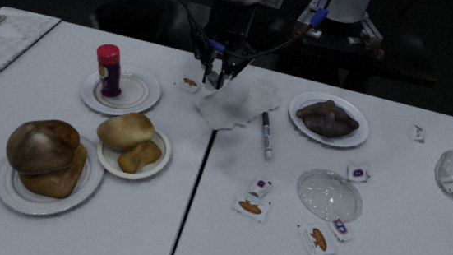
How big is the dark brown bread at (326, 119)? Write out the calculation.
Physical size ~ 10.7 cm
Opposite edges: (309, 105), (345, 135)
Size in the image = sqrt((345 - 309)**2 + (135 - 105)**2) = 47 px
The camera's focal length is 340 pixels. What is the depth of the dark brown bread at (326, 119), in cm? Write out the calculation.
Distance = focal length * physical size / size in the image = 340 * 10.7 / 47 = 77.4 cm
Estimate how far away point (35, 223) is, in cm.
57.1
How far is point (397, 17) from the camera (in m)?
1.284
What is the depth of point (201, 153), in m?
0.718
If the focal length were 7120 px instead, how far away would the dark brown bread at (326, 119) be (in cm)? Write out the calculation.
Distance = focal length * physical size / size in the image = 7120 * 10.7 / 47 = 1620.9 cm
